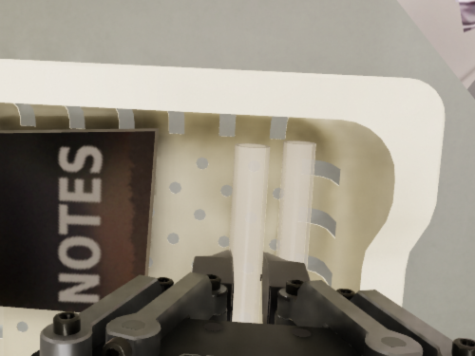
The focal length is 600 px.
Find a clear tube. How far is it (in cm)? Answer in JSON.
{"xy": [297, 234], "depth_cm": 24.1}
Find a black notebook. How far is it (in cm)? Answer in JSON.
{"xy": [66, 251], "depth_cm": 24.7}
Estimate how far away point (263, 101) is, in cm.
17.0
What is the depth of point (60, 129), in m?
0.255
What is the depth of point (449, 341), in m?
0.121
